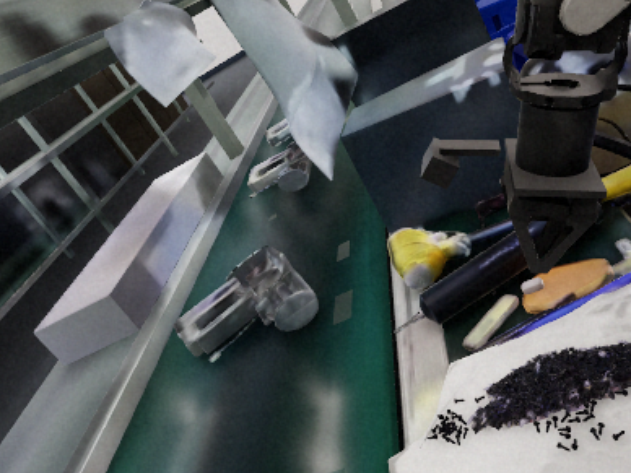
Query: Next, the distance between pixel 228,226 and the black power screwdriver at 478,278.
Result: distance from pixel 228,226 to the black power screwdriver at 478,278 is roughly 860 mm
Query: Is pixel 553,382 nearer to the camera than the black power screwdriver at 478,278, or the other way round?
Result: Of the black power screwdriver at 478,278 and pixel 553,382, the lower depth value goes to pixel 553,382.
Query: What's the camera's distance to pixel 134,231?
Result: Pixel 134,231 has a depth from the camera of 1284 mm.
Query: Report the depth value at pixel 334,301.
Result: Relative to the camera, pixel 334,301 sits at a depth of 830 mm.
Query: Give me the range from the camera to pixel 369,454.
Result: The depth of pixel 369,454 is 562 mm.
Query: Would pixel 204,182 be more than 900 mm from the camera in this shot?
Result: Yes.
